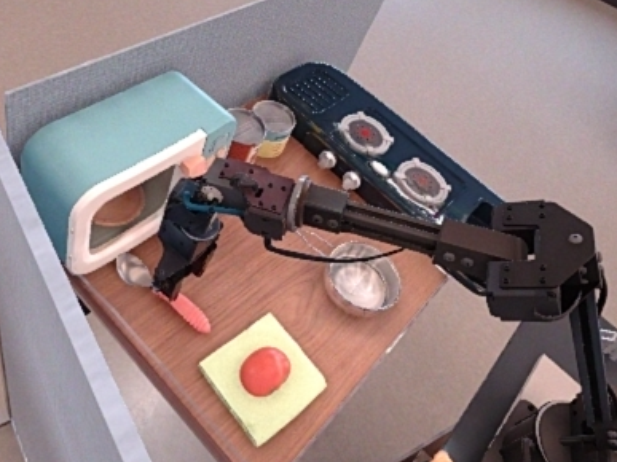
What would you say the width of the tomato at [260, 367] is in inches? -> 2.1 inches
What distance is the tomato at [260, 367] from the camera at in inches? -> 23.9 inches
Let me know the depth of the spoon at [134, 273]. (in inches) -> 26.4 inches
